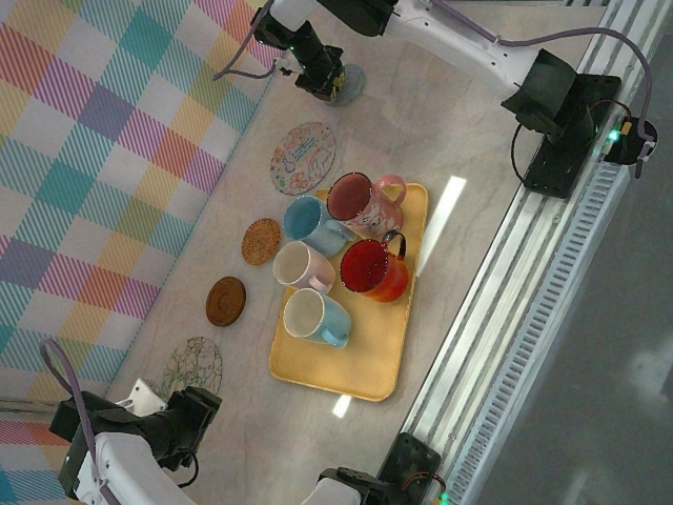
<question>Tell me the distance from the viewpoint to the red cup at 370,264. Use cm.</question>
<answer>About 87.1cm from the camera.</answer>
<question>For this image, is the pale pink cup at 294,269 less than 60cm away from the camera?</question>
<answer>No.</answer>
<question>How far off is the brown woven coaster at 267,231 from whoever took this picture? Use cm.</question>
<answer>About 106.8cm.</answer>
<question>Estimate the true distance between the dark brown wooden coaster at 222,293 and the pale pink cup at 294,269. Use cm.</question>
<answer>The distance is about 23.8cm.</answer>
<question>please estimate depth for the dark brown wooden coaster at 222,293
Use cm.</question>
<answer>Estimated at 108.1cm.</answer>
